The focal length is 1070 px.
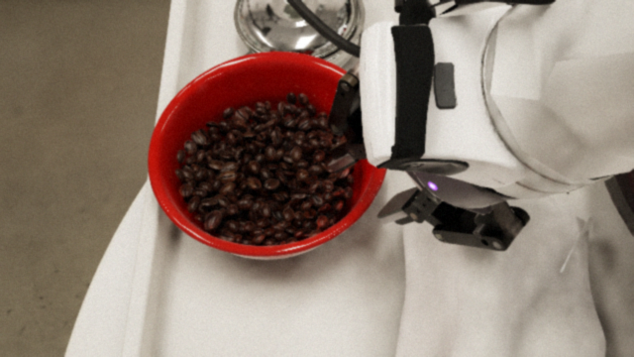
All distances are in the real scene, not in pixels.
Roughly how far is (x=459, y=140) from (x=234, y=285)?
297 mm

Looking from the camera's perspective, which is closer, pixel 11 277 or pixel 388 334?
pixel 388 334

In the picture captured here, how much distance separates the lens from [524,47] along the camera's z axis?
1.471 ft

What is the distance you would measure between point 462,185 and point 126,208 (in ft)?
3.852

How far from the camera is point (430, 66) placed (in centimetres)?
46.3

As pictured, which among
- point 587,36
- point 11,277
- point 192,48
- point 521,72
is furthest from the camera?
point 11,277

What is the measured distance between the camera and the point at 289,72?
2.504 feet

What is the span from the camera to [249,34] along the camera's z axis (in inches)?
31.52

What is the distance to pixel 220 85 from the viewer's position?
762 millimetres

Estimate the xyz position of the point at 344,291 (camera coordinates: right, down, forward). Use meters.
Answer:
(0.018, 0.075, 0.716)

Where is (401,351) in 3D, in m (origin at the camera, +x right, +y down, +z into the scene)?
(0.054, 0.110, 0.680)

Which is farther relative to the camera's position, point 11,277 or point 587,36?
point 11,277

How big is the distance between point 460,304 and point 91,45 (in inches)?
51.16

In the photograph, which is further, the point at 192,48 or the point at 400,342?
the point at 192,48

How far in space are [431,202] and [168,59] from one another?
11.16 inches

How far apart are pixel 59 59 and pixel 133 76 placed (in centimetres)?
13.6

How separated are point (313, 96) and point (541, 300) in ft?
0.724

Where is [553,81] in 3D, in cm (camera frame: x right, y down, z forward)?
(9.3, -3.8, 42.3)

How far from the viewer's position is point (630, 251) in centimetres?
71.8

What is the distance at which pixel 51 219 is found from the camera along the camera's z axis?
64.50 inches

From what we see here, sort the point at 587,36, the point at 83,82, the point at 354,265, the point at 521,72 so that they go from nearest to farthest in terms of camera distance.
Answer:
the point at 587,36 < the point at 521,72 < the point at 354,265 < the point at 83,82

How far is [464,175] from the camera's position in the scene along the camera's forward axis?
1.599 feet

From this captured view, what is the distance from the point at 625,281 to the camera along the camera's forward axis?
706 millimetres
